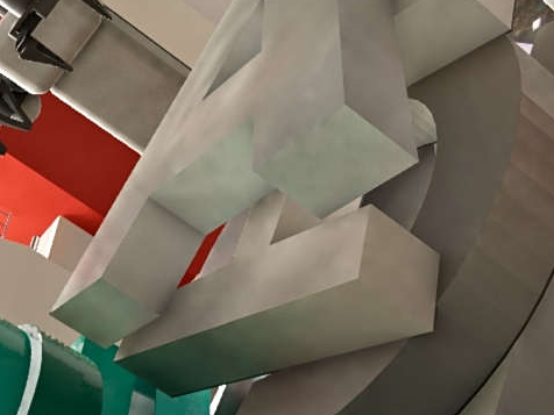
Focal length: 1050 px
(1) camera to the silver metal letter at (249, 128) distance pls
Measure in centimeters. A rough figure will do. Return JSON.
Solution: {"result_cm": 64}
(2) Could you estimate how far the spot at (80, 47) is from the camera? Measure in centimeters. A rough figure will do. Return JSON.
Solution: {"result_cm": 181}
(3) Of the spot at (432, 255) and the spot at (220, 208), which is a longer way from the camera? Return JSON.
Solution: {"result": "spot at (220, 208)"}
